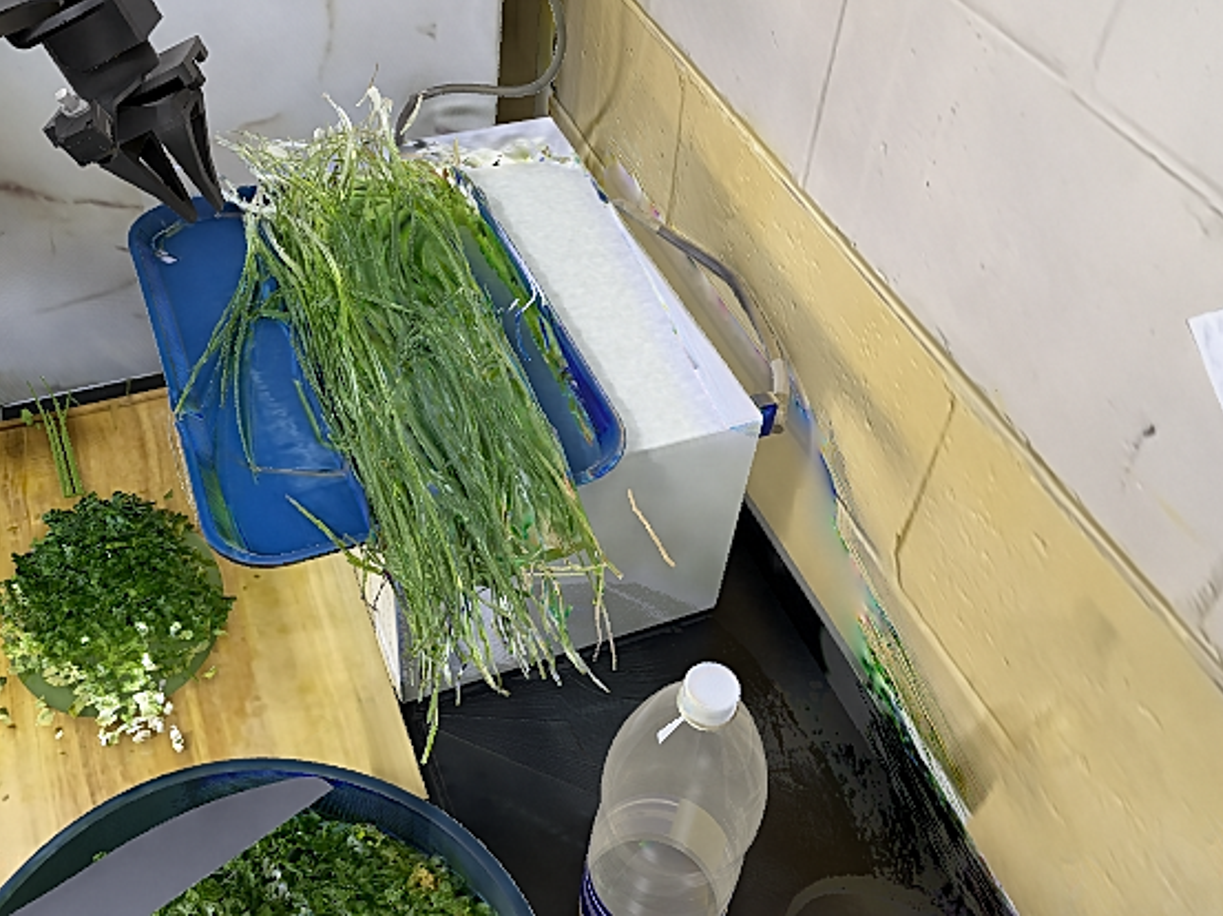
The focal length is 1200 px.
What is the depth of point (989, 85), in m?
0.676
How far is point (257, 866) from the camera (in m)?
0.744
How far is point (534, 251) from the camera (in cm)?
101.1
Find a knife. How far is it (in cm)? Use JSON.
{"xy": [131, 875], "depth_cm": 62.4}
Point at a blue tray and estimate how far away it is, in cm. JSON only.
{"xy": [266, 529], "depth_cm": 77.6}
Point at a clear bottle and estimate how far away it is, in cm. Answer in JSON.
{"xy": [711, 782], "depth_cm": 64.6}
